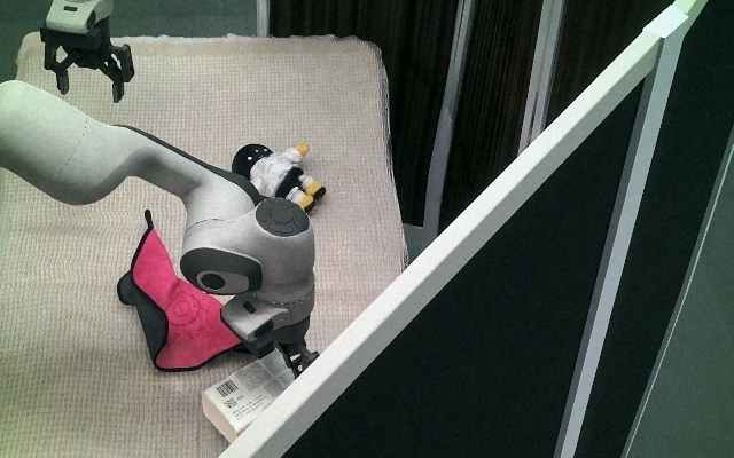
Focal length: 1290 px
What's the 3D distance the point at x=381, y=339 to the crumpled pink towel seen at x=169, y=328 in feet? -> Approx. 4.4 feet
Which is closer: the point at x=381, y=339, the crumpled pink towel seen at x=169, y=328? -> The point at x=381, y=339
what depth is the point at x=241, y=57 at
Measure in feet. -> Approx. 8.5 feet
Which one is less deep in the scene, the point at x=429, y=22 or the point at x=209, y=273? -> The point at x=209, y=273
